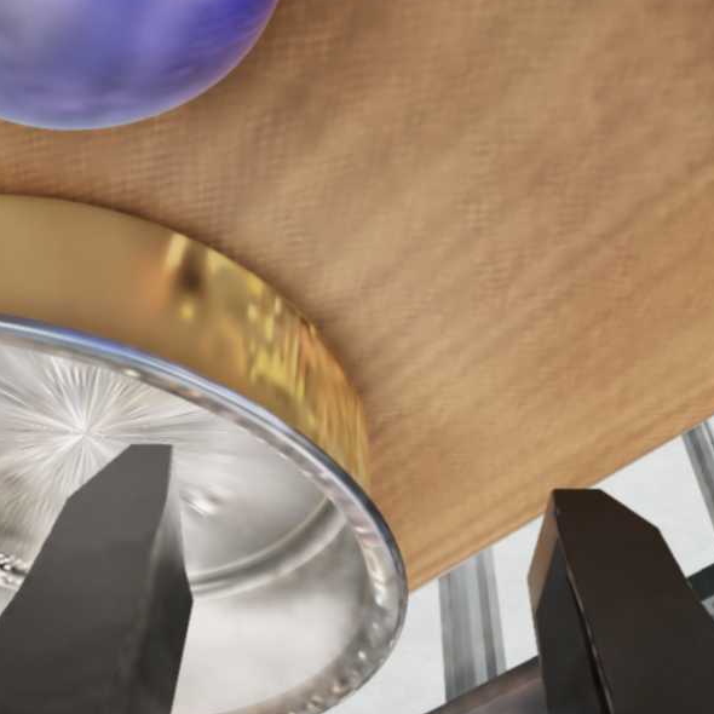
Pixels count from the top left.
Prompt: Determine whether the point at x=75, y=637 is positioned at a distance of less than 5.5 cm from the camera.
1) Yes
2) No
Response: 2) No

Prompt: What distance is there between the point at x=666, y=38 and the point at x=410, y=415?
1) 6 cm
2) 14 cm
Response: 1) 6 cm

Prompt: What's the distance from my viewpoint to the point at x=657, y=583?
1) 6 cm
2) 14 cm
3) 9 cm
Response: 3) 9 cm

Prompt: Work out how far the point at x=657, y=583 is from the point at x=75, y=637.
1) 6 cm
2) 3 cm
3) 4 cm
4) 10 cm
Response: 1) 6 cm

